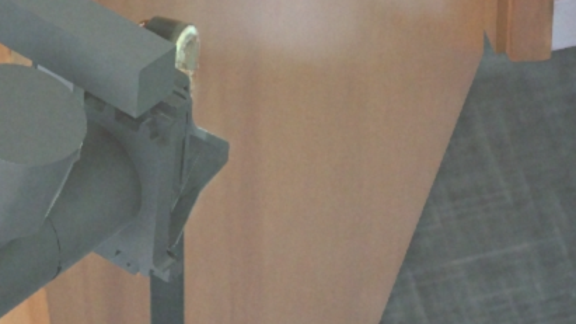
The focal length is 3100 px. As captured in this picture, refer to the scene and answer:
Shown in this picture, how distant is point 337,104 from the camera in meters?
2.226

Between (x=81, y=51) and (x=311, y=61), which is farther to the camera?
(x=311, y=61)

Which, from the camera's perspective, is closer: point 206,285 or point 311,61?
point 206,285

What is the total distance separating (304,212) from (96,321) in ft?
1.590

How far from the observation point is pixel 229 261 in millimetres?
2014

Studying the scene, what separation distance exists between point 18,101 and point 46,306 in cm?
37.4

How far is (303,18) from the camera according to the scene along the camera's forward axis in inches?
81.11

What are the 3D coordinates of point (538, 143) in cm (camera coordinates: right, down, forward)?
(22.0, -1.6, 272.3)

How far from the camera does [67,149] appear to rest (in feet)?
4.166

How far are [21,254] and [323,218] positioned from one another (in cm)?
95.7

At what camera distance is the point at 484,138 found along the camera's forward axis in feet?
8.953

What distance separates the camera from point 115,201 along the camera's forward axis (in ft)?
4.478

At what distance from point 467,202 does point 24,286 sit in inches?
54.33

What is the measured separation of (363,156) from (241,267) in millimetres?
330

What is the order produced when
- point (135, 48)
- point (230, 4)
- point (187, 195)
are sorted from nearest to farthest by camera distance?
point (135, 48) < point (187, 195) < point (230, 4)

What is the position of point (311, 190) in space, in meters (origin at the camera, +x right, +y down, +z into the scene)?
(0.017, 0.020, 2.210)

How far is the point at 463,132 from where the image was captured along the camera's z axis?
2.733 metres

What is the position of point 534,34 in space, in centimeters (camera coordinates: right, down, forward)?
(21.9, -11.3, 275.7)

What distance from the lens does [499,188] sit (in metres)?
2.692

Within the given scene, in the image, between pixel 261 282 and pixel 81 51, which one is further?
pixel 261 282

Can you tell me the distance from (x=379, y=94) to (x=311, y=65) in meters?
0.254

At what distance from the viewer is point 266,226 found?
2.098m

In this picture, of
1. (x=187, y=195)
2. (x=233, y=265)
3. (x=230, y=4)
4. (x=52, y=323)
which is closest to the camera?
(x=187, y=195)
